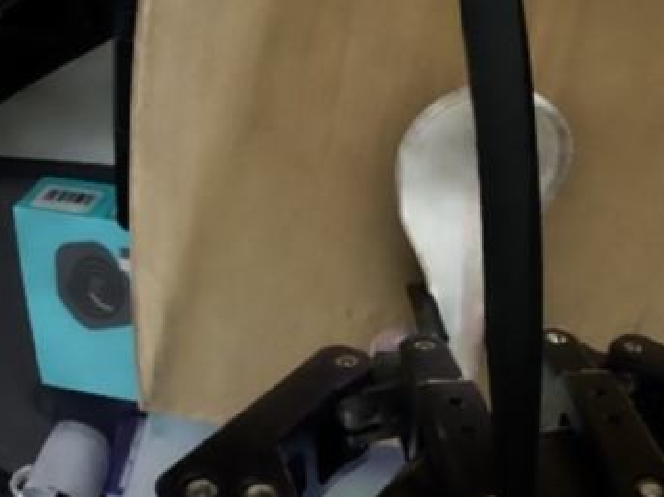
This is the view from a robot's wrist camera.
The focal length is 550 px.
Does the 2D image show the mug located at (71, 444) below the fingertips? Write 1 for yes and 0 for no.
1
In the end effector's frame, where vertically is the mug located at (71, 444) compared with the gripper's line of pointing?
down: 243mm
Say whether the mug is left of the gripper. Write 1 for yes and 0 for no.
1
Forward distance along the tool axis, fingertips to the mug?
~206mm
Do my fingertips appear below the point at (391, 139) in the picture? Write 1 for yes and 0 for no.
1
